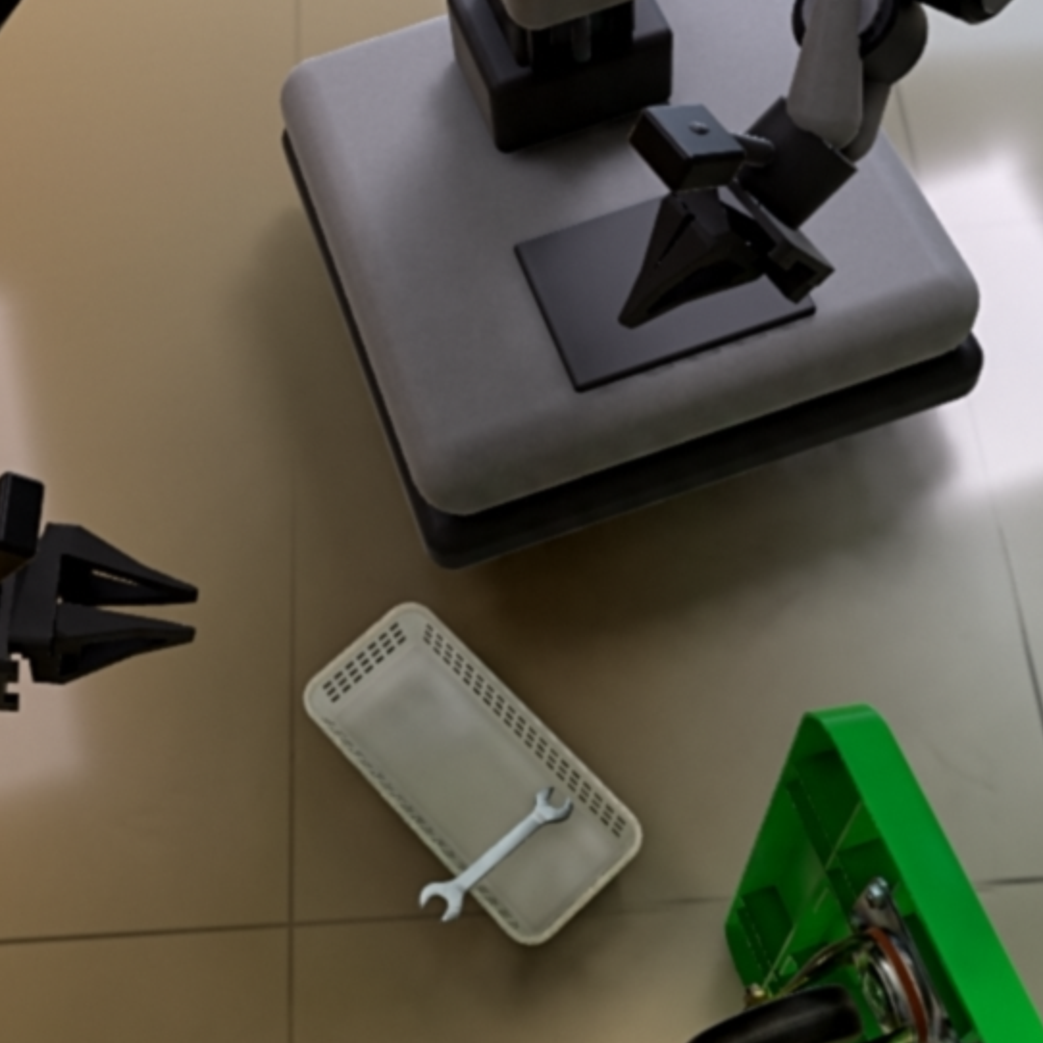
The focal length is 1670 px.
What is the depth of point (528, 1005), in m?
1.255
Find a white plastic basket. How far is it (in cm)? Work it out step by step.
Position in the image: (420, 718)
Opposite edges: (350, 646), (591, 896)
Apparent size = √((591 - 350)² + (896 - 646)²) = 347 px
Real size ≈ 27.4 cm
Distance from the camera = focal length · real size / apparent size = 1670 · 27.4 / 347 = 131.9 cm
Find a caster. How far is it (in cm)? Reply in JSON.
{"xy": [801, 1018], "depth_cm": 83.3}
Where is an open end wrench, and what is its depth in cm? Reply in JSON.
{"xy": [493, 857], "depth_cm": 127.0}
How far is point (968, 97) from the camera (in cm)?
163.4
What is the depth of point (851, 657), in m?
1.361
